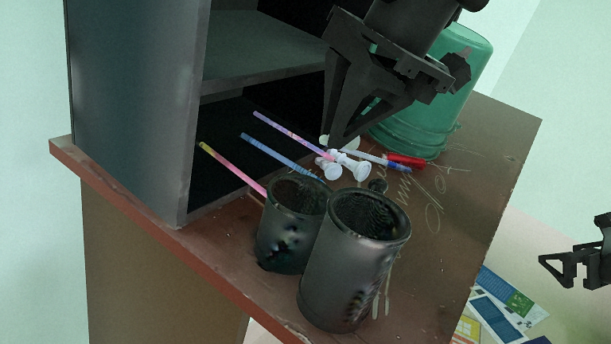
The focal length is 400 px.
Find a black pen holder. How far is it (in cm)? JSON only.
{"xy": [336, 232], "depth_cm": 27.8}
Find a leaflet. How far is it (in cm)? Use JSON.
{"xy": [519, 319], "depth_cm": 190.7}
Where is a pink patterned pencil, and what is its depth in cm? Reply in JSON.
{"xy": [205, 146], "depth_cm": 46.4}
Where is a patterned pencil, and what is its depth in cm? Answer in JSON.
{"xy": [293, 135], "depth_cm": 54.3}
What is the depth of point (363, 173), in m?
0.522
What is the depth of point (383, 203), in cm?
31.7
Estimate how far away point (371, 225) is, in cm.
33.1
